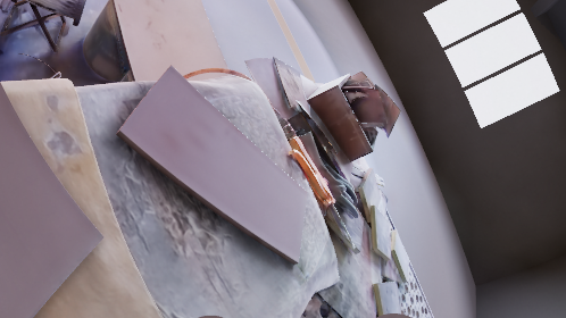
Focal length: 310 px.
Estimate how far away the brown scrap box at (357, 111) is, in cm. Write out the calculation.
Actual size ≈ 17.5 cm
Opposite edges: (333, 80), (376, 136)
Size in pixels = √((376 − 333)² + (136 − 80)²) = 71 px
Distance from the camera = focal length × actual size / size in pixels = 310 × 17.5 / 71 = 76.4 cm
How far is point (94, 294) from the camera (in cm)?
18.2
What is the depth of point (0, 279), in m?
0.119
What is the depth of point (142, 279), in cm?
22.4
